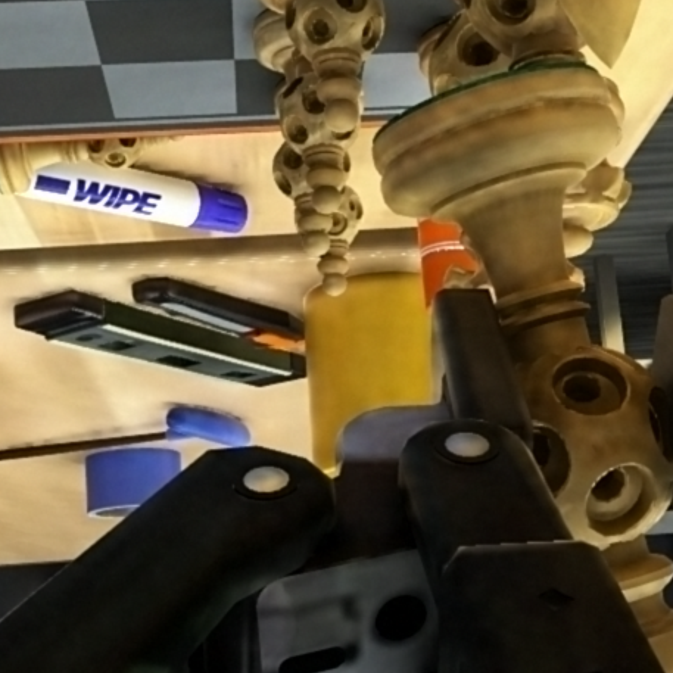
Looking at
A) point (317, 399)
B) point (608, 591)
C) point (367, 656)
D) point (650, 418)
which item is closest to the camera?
point (608, 591)

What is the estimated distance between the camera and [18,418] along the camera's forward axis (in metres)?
1.01

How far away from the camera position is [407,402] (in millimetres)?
683

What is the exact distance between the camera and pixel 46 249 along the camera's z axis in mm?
667

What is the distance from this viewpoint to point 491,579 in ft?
0.31

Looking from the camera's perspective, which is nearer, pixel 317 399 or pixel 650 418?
pixel 650 418

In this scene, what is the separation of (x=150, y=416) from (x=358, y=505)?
0.93 metres

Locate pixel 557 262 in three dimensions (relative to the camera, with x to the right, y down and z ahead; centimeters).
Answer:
(2.7, -0.9, 16.3)

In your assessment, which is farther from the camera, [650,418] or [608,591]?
[650,418]

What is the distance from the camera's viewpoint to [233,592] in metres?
0.11

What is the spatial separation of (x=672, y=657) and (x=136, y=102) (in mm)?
320

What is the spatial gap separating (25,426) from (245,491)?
0.95 m

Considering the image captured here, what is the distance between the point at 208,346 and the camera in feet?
2.58

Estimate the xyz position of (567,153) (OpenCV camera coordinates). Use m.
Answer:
(0.027, -0.021, 0.159)

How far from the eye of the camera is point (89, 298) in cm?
70.3

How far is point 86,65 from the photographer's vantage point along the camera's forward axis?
408 millimetres

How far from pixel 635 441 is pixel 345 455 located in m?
0.04
